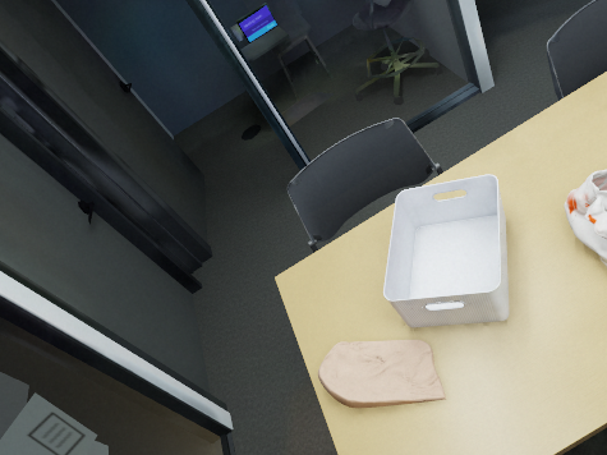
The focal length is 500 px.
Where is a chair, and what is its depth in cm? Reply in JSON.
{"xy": [395, 161], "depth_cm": 174.1}
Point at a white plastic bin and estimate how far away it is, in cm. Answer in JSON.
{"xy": [465, 258], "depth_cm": 141.4}
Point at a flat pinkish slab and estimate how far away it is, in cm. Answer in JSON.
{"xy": [366, 371], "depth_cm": 128.1}
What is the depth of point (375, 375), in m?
1.266
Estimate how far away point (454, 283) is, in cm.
138.0
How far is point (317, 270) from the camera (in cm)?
161.8
